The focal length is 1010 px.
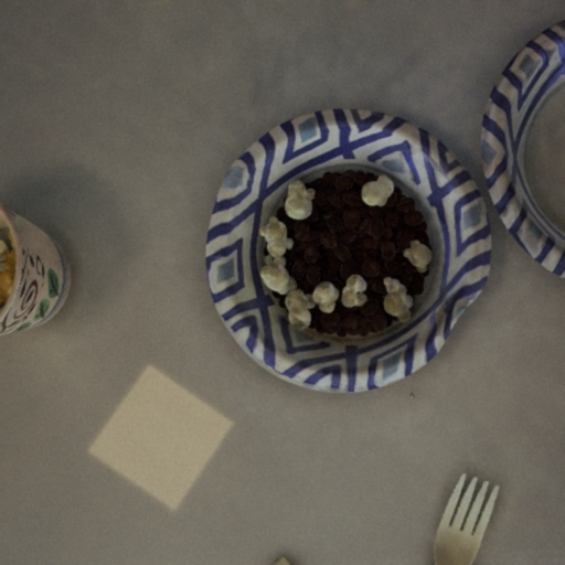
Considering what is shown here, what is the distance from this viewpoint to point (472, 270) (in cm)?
52.5

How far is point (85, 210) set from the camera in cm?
58.6

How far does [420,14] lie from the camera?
0.573 meters

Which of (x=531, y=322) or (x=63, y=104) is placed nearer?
(x=531, y=322)

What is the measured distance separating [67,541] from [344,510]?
6.25 inches

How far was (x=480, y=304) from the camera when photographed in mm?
559

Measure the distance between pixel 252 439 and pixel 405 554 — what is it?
0.345 feet

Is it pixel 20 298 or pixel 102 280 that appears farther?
pixel 102 280

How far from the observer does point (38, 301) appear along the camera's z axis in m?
0.524

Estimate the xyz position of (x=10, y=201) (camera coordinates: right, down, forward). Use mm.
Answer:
(-159, -48, 591)

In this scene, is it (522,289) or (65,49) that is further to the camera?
(65,49)

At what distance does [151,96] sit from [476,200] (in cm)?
19.8

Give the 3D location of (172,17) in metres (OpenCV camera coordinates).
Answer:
(-0.064, -0.155, 0.589)

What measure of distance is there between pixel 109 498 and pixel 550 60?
13.44 inches

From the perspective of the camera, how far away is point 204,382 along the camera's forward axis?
1.877ft

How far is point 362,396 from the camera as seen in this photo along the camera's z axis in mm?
562

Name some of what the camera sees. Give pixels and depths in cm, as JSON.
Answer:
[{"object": "bowl", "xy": [412, 146], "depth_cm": 53.4}, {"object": "cream plastic fork", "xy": [447, 550], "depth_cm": 54.8}]

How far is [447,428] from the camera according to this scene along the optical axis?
556 mm
